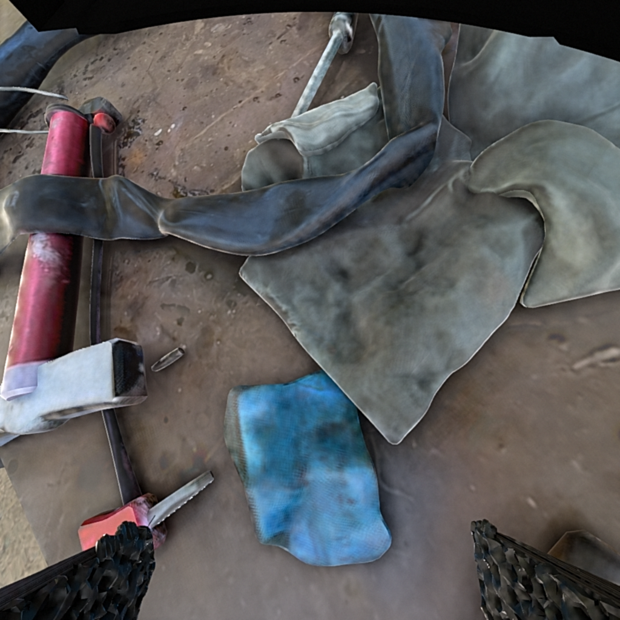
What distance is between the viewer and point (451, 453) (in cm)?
13.7

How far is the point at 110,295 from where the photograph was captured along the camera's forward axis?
0.22m

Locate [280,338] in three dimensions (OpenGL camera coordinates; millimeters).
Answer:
(-18, -18, -174)

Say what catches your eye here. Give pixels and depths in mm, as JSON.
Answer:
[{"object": "red hand pump", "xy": [47, 316], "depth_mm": 180}, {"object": "blue crumpled scrap", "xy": [313, 460], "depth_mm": 130}, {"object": "black rubber inner tube", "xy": [418, 66], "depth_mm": 129}]

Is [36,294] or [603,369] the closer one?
[603,369]

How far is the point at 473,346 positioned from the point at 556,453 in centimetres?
6.1

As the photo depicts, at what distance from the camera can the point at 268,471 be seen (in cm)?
12.5

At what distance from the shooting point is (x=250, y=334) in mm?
180

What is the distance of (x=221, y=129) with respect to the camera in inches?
9.37

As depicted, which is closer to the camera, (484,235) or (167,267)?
(484,235)

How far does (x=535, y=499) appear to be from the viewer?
12.5 cm

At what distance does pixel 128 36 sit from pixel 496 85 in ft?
1.28

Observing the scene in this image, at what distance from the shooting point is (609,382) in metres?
0.13

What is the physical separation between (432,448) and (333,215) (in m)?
0.12

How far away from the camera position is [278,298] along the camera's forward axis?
164 millimetres

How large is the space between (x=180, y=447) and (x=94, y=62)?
0.42 meters

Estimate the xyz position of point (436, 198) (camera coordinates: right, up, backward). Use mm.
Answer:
(60, 53, -135)
